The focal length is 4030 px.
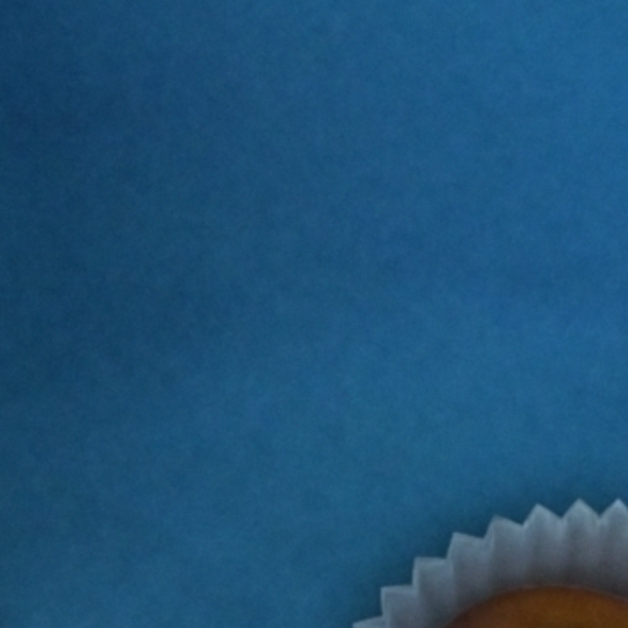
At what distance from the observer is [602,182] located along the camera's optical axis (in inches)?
17.92

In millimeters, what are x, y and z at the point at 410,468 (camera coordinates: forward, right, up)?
(439, 10, -17)

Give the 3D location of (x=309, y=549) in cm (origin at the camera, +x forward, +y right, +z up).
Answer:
(43.4, 0.0, -2.5)

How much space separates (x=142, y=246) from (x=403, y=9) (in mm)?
43

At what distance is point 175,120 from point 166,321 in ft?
0.081

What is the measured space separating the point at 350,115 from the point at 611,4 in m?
0.034

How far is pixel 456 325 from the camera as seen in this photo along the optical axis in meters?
0.446

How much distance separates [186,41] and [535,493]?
0.066 m

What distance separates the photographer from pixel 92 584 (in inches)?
16.96

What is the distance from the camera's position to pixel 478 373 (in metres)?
0.444

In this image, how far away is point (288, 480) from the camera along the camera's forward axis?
17.22 inches

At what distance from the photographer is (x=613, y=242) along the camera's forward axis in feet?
1.484

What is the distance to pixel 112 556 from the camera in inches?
17.02

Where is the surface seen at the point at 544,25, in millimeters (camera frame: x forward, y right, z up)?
(463, 26, 33)

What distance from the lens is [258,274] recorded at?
0.447 metres

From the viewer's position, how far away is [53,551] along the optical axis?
432mm
